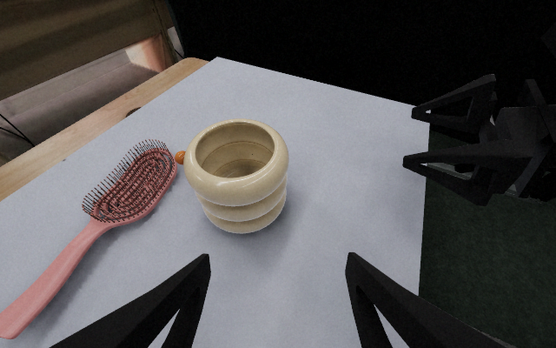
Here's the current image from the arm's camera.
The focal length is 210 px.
Query: In the real world, how wide is the cream ringed cup? Reply in plain English.
Result: The true width of the cream ringed cup is 10.3 centimeters.
